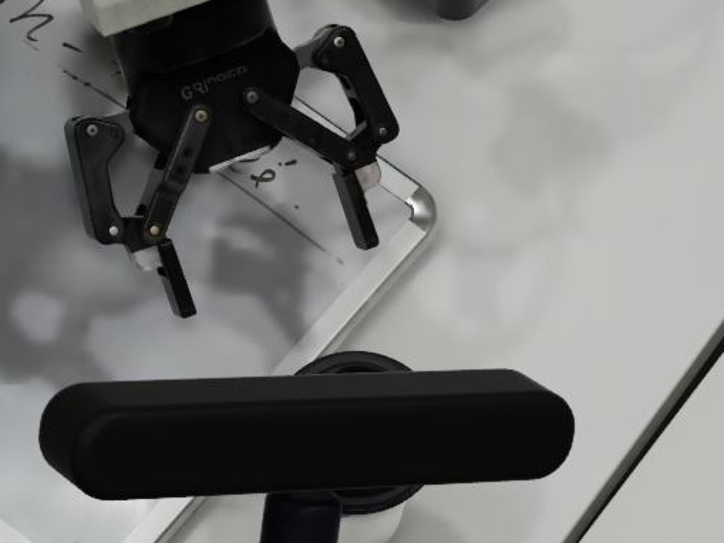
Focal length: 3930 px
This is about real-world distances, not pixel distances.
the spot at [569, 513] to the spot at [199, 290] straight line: 21 centimetres
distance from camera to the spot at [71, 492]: 190 centimetres
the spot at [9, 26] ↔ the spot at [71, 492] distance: 26 centimetres
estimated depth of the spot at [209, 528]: 190 centimetres
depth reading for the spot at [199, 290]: 195 centimetres
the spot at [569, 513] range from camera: 191 centimetres
